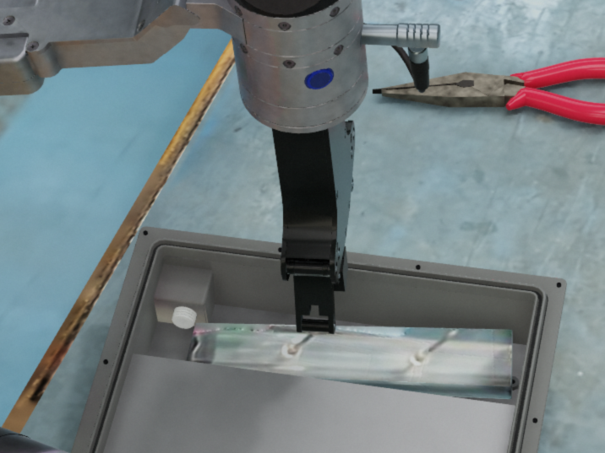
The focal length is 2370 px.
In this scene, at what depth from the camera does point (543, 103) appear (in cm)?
134.2

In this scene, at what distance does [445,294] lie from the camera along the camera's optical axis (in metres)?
1.186

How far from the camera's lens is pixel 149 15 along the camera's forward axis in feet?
3.299

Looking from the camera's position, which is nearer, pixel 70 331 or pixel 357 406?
pixel 357 406

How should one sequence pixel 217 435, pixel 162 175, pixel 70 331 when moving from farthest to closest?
pixel 162 175, pixel 70 331, pixel 217 435

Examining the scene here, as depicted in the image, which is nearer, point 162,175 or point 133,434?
point 133,434

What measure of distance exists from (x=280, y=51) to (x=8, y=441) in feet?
0.974

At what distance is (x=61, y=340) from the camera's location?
4.030ft

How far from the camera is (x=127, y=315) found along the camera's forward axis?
1184 mm

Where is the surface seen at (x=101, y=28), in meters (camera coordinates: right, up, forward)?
(-0.086, 0.085, 1.017)

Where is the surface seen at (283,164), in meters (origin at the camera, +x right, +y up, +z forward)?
(-0.008, 0.028, 1.054)

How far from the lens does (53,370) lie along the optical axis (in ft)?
3.977

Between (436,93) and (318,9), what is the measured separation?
1.284 feet

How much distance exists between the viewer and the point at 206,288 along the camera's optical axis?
1204mm

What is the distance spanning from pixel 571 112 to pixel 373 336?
0.220m

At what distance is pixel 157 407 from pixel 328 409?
0.083 meters

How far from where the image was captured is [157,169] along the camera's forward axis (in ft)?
4.348

